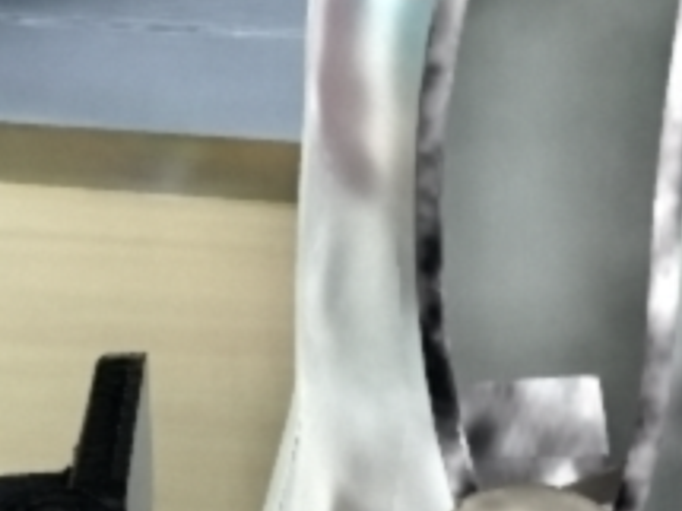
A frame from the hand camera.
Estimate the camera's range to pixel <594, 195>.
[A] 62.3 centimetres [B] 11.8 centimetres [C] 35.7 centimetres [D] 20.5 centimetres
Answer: D
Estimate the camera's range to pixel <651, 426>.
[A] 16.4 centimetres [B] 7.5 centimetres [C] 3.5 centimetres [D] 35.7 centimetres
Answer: A
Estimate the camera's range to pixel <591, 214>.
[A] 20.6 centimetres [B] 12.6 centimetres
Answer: A
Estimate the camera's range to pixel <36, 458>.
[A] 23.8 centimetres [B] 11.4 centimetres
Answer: A
